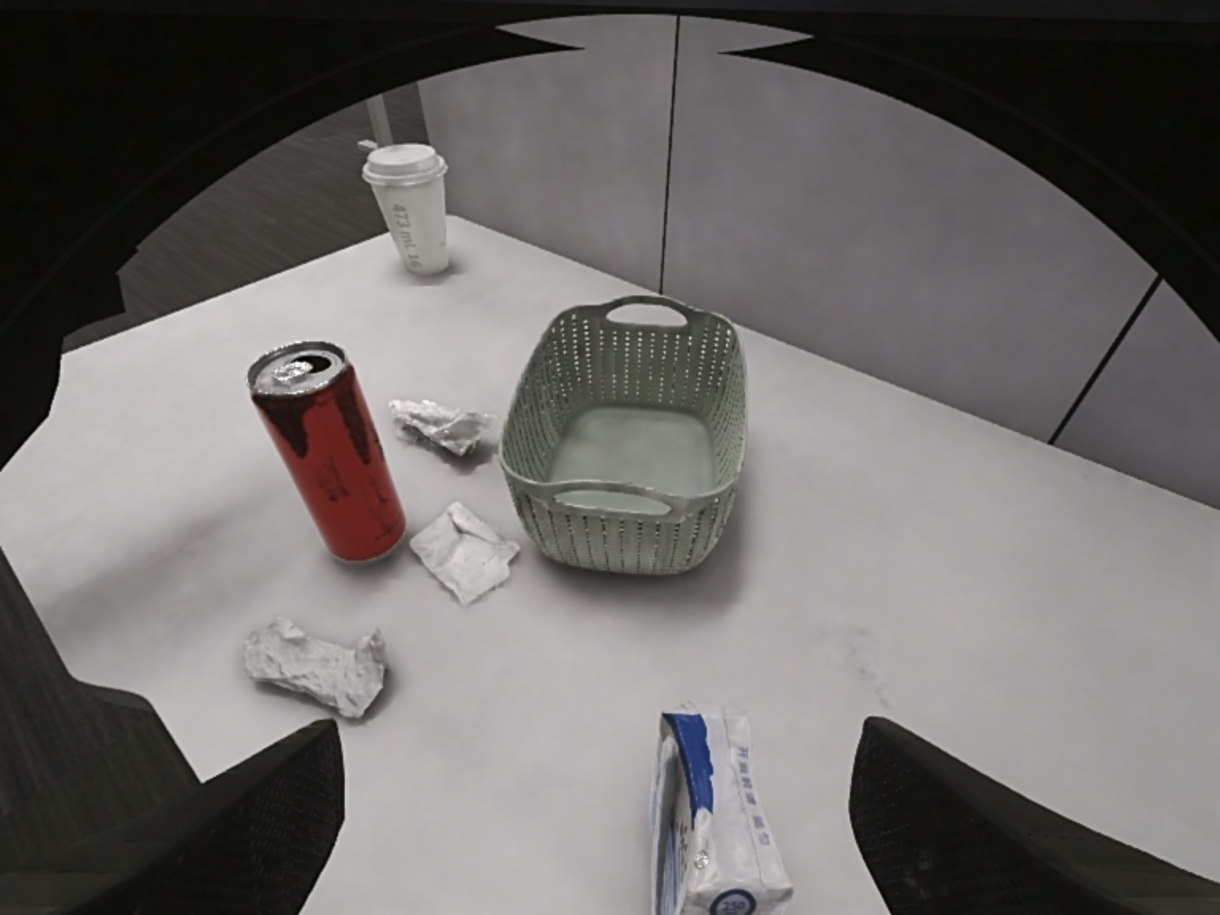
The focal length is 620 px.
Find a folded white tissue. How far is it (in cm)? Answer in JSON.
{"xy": [455, 556], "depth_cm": 42.3}
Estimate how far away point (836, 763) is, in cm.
32.9
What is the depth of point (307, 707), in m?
0.355
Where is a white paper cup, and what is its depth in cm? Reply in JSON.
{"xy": [420, 235], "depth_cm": 71.3}
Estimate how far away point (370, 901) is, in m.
0.287
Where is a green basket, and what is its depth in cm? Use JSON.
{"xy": [623, 490], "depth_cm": 34.1}
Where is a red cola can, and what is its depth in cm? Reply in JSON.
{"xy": [367, 512], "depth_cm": 39.9}
